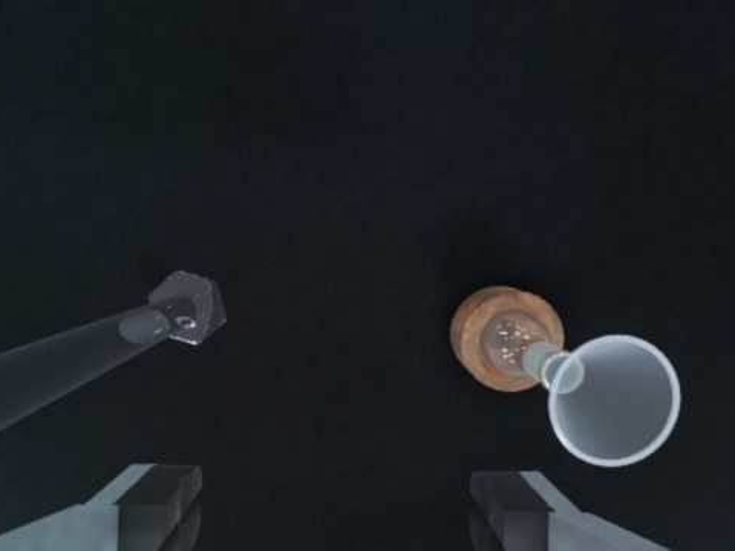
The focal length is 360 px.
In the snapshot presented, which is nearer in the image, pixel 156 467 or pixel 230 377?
pixel 156 467

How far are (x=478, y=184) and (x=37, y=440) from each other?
0.431 metres

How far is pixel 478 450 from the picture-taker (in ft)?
1.048

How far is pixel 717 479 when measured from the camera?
1.101ft

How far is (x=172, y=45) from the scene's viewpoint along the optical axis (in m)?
0.270

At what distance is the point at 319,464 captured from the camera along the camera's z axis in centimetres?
31.2

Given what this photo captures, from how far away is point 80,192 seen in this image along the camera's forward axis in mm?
276

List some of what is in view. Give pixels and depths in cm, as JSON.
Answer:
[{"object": "round bottom flask", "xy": [513, 345], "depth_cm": 25.2}, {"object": "clear funnel", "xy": [628, 401], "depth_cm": 19.6}]

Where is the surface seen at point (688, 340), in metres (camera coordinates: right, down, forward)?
(0.270, 0.055, 0.320)

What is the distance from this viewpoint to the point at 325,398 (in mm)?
306

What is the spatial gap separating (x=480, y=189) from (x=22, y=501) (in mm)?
476

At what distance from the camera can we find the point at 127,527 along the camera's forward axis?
0.207 ft

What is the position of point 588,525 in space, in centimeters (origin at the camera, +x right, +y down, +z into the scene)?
(3.8, 4.3, 6.5)

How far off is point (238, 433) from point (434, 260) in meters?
0.223

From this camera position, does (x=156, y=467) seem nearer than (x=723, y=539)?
Yes

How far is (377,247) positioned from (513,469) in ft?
0.752

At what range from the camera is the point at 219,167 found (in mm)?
281

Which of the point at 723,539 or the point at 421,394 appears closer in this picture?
the point at 421,394
